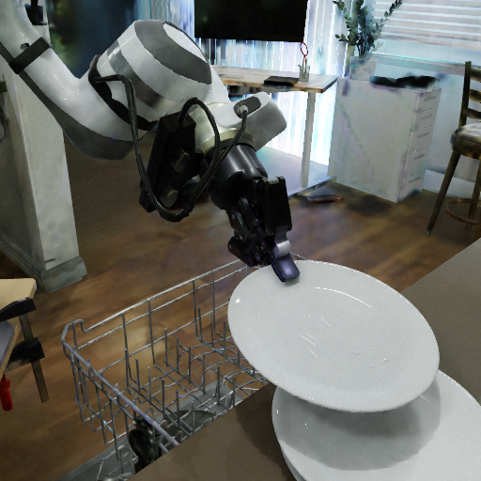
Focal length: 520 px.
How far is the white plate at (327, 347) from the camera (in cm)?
47.0
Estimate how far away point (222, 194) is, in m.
0.597
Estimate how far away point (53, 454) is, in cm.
156.4
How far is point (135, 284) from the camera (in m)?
2.430
